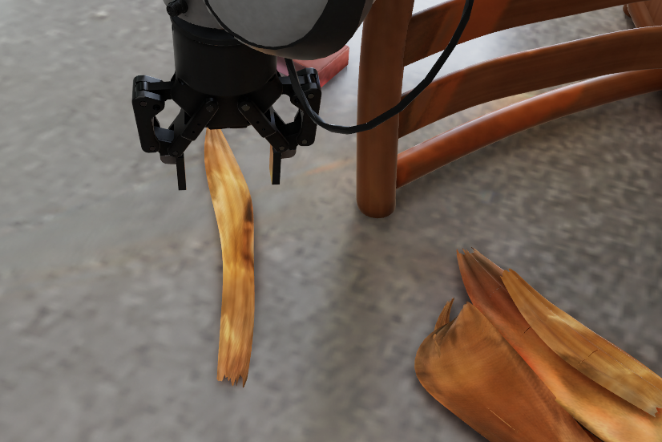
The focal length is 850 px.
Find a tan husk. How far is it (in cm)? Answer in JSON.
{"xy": [599, 367], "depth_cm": 63.8}
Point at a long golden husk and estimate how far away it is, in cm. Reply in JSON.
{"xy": [234, 295], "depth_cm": 72.3}
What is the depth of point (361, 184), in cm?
77.1
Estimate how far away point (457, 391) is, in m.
0.663
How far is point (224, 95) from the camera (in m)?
0.599
